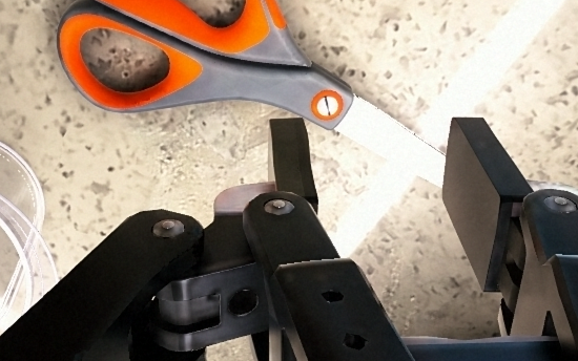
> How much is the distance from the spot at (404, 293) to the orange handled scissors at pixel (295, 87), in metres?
The estimated distance from the orange handled scissors at pixel (295, 87) to the spot at (404, 293) is 0.110 metres.
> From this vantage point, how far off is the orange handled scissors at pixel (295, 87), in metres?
In camera coordinates, the orange handled scissors at pixel (295, 87) has a depth of 0.266 metres.
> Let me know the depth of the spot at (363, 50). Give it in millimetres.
The camera sees the spot at (363, 50) at a depth of 274 millimetres.
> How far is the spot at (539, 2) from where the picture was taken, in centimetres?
From where the picture was taken, the spot at (539, 2) is about 26.9 centimetres away.
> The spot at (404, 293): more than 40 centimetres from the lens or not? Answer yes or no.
no
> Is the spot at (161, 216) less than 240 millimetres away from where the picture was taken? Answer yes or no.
yes
